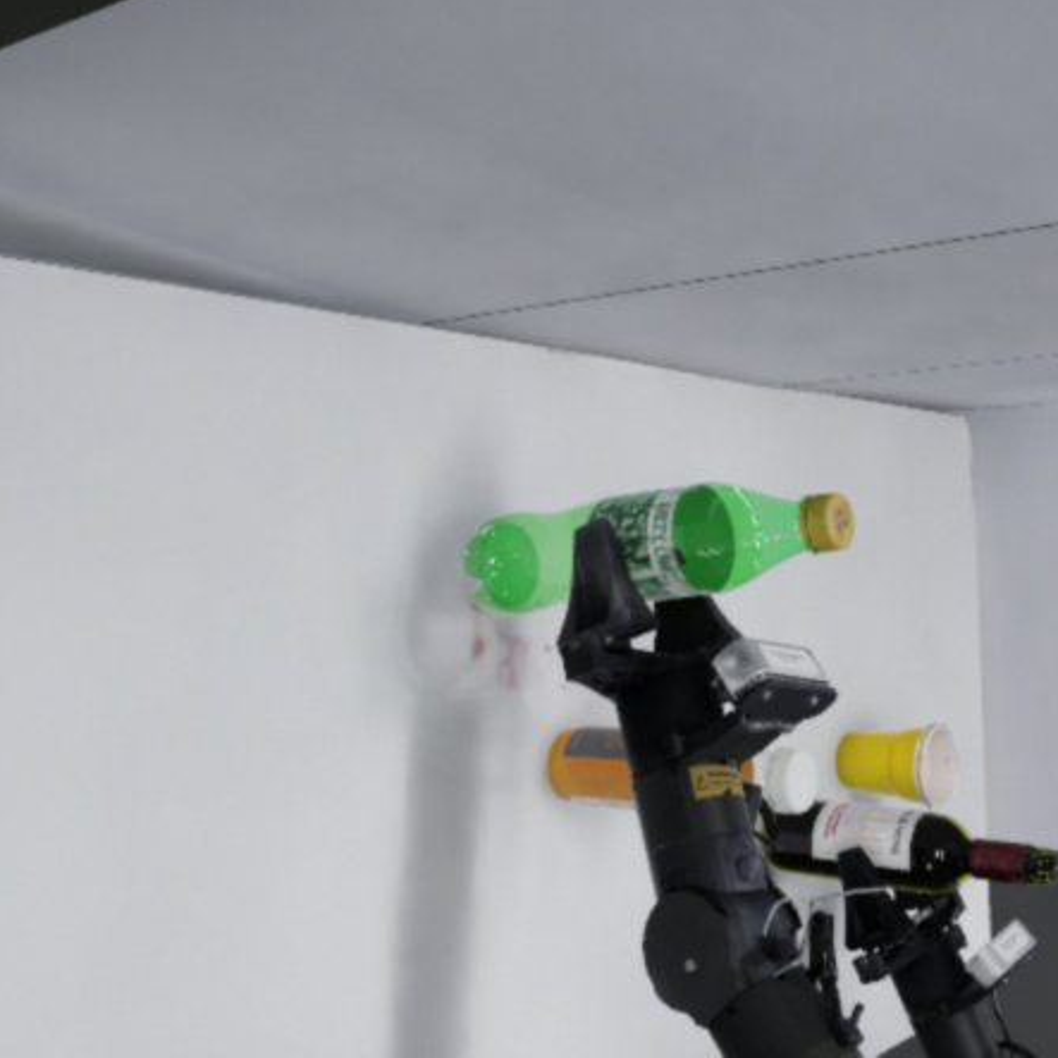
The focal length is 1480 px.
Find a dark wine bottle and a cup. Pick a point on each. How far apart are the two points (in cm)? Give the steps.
Dark wine bottle: pixel (906, 865), depth ~ 111.7 cm
Cup: pixel (944, 770), depth ~ 130.2 cm
Gap in the image plane ~ 7.1 cm
Depth gap = 130.2 - 111.7 = 18.5 cm
Straight-line distance = sqrt(gap in the image plane**2 + depth gap**2) = sqrt(7.1**2 + 18.5**2) = 19.8 cm
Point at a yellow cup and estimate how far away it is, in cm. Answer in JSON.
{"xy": [894, 753], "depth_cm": 126.4}
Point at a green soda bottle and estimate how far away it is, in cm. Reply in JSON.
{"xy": [751, 529], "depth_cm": 77.4}
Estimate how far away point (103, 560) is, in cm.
73.7
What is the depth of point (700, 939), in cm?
72.2
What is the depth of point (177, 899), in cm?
76.1
